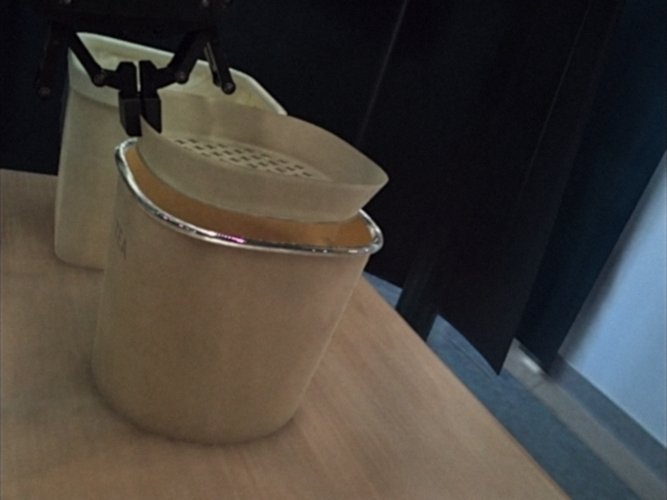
Looking at this photo, what's the depth of the cream perforated strainer tray at pixel 304,187? Answer in centimeters. Tell me briefly.
30.1cm or so.
Distance from the surface at 378,476 to the surface at 268,475? Answer in centimeters. Tell me briefly.
Somewhere around 6.8cm.
What depth would a depth sensor at the camera report for the surface at 268,475? Answer in centimeters. Tell me briefly.
Looks like 34.9cm.
For this image, is the camera closer to the surface at 489,488 or not, when compared with the surface at 196,416?
no
Please compute the straight-line distance between the surface at 489,488 and the cream perforated strainer tray at pixel 304,187. Answer in centimeters. Tell me briefly.
Just about 23.1cm.
What's the range from the camera to the surface at 235,433? Answer in centimeters. Tell me briefly.
About 35.9cm.
What's the camera's distance to the surface at 125,358? Answer in centimeters. Tell me briefly.
About 33.9cm from the camera.
